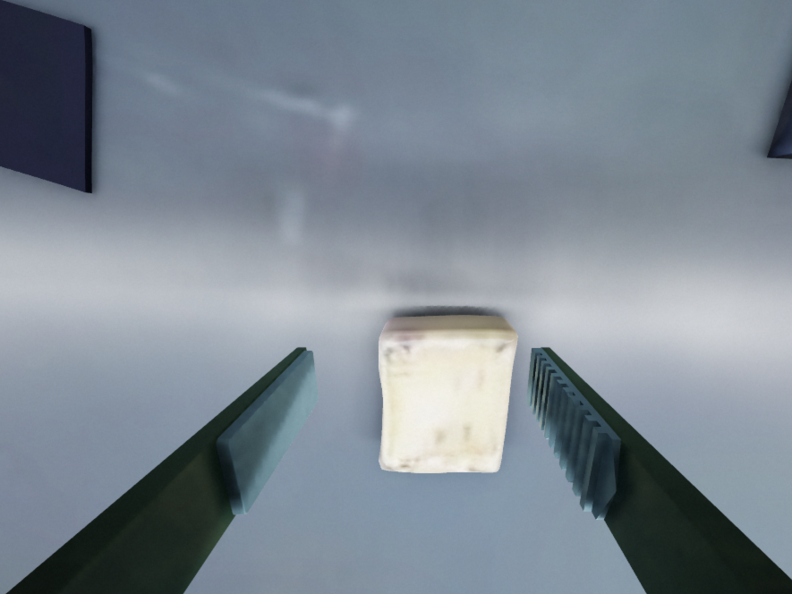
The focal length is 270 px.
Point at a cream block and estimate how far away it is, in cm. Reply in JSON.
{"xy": [434, 424], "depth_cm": 15.7}
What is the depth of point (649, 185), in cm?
14.8
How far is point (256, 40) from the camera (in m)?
0.133
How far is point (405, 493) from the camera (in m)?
0.202
